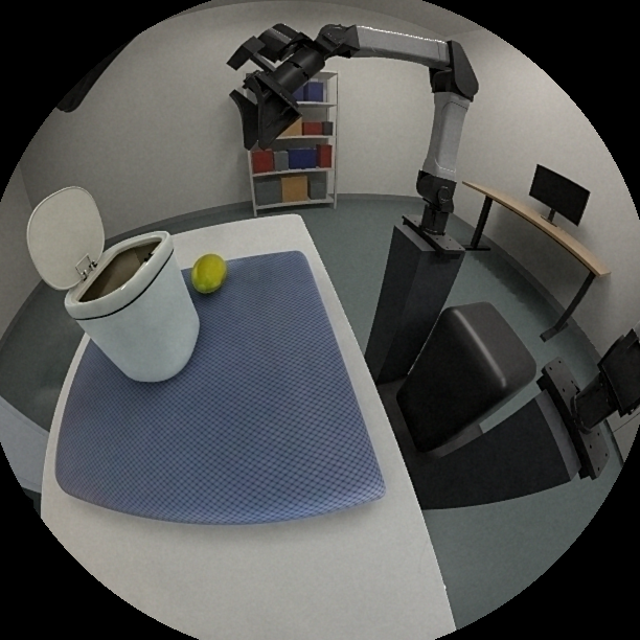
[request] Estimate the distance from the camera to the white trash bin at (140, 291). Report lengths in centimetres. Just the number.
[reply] 15.6
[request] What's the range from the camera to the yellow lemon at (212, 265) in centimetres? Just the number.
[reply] 31.1
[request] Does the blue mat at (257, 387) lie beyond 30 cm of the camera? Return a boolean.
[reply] false
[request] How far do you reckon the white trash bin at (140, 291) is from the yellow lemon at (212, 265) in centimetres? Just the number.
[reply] 16.4
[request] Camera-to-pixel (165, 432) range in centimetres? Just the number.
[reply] 18.5
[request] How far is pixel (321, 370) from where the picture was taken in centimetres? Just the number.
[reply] 24.9
